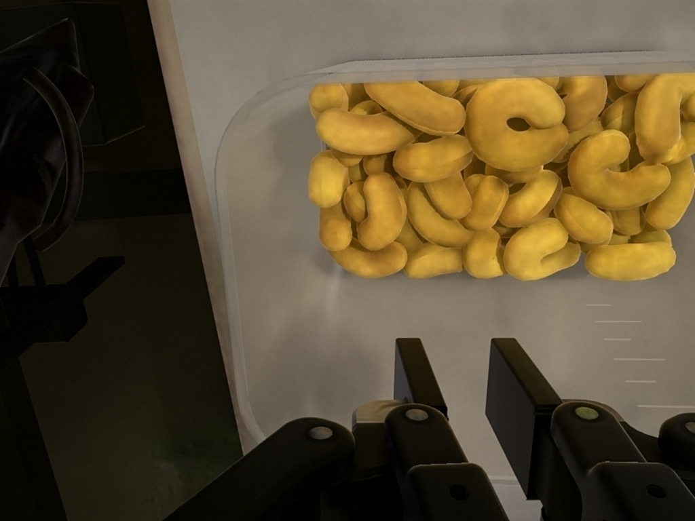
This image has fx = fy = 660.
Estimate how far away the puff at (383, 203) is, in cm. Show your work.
Actual span ≈ 3.0 cm
Endpoints: (378, 249), (388, 173)
Apparent span = √((388 - 378)² + (249 - 173)²) = 77 px
Distance from the camera = focal length × actual span / apparent span = 660 × 3.0 / 77 = 25.7 cm
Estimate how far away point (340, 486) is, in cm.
11.3
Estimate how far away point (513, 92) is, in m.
0.224
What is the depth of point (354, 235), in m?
0.287
